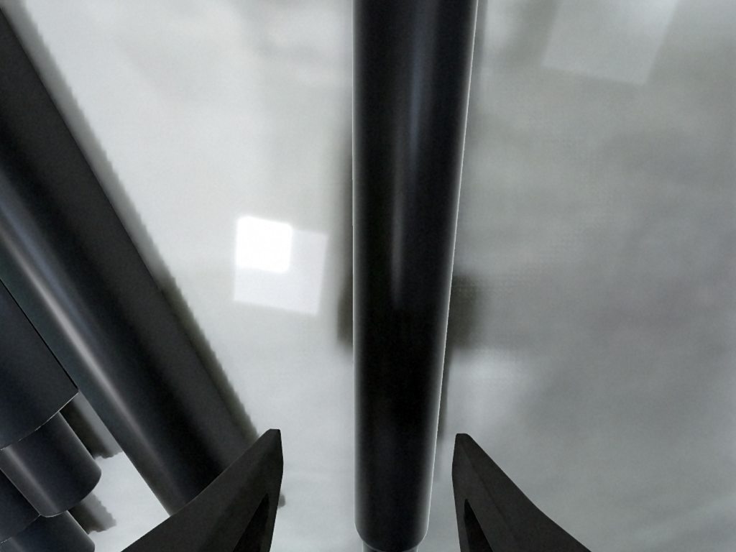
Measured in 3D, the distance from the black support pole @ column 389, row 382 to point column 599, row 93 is 9.7cm.
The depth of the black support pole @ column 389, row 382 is 11.7cm.
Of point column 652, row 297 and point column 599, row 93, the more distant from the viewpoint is point column 652, row 297.
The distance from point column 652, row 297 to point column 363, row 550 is 13.8cm.
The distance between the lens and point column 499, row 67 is 11.1cm.
